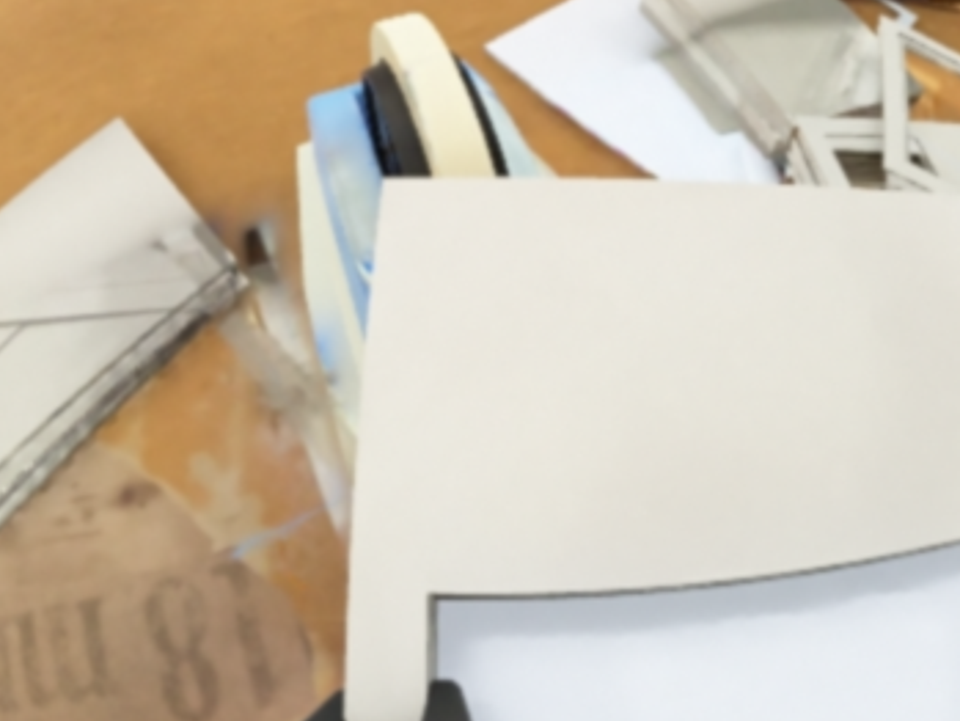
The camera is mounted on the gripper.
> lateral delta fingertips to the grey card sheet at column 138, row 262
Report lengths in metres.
Looks like 0.131 m to the left.
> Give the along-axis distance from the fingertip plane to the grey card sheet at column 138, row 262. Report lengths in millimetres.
About 177 mm.
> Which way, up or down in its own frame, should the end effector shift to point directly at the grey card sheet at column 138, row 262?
Shift up.
